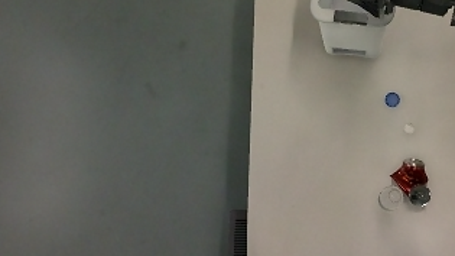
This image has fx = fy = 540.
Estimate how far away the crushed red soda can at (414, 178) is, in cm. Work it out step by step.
True span ≈ 11.1 cm
Endpoints: (403, 164), (430, 199)
Apparent span = sqrt((430 - 403)^2 + (199 - 164)^2) = 44 px
Distance from the camera = focal length * true span / apparent span = 540 * 11.1 / 44 = 136.2 cm
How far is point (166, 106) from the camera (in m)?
2.360
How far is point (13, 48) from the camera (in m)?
2.517
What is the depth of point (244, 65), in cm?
237.5
